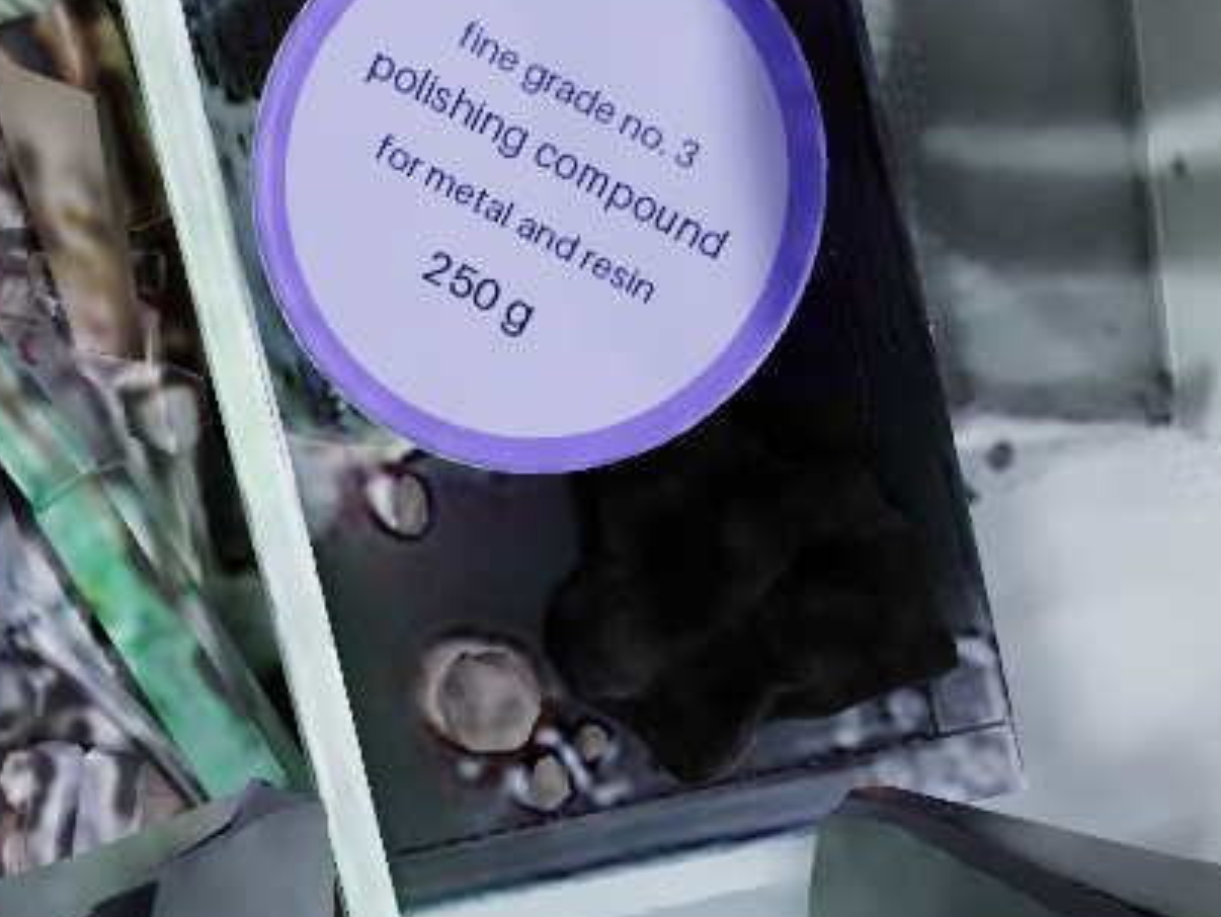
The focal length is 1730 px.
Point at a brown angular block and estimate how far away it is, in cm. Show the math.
Pixel: (74, 195)
Opposite edges: (40, 76), (139, 360)
Size in the image = √((139 − 40)² + (360 − 76)²) = 301 px
Real size ≈ 5.6 cm
Distance = focal length × real size / size in the image = 1730 × 5.6 / 301 = 32.2 cm
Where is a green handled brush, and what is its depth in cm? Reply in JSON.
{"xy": [220, 736], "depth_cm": 34.2}
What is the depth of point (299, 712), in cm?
32.0
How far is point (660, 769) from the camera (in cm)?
37.7
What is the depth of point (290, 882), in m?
0.095
